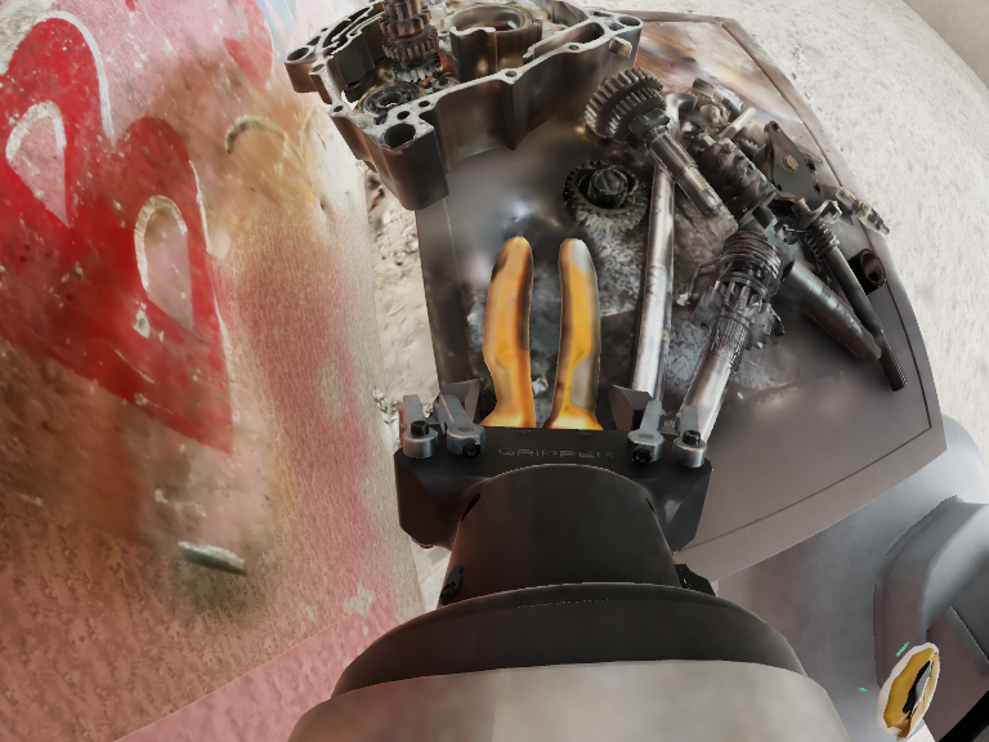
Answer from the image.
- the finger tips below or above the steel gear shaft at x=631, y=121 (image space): below
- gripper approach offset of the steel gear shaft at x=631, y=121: 2.2 inches
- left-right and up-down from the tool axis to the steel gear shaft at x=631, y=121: right 2.3 inches, up 6.4 inches
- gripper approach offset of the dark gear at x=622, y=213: 2.0 inches
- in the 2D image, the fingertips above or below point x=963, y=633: above
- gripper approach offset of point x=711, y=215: 1.4 inches
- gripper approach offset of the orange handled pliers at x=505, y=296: 0.4 inches
